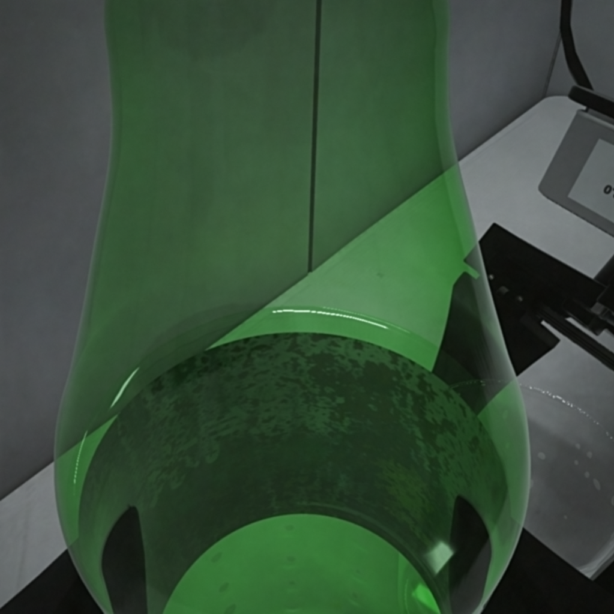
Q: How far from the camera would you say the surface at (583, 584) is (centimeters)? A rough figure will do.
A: 8 centimeters
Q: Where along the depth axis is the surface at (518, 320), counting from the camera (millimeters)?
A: 232 millimeters
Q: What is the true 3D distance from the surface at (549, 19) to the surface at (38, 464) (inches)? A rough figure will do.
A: 23 inches
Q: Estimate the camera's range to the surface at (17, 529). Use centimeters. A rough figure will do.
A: 29 centimeters
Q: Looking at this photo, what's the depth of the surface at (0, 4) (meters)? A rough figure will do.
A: 0.21 meters
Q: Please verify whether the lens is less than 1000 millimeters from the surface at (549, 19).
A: yes
